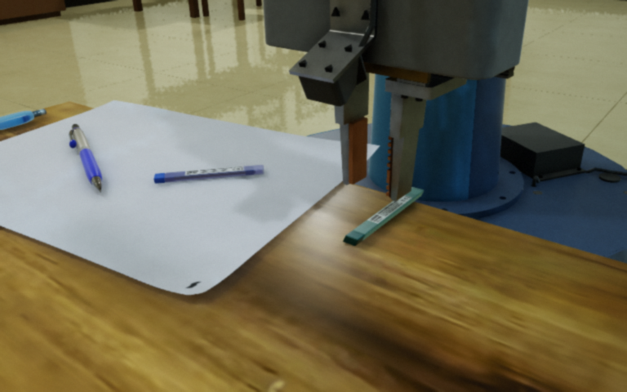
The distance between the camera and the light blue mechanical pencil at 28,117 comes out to 512 millimetres.
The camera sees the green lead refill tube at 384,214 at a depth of 327 millimetres.
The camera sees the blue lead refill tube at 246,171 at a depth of 387 millimetres.
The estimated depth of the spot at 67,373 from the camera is 227 millimetres.
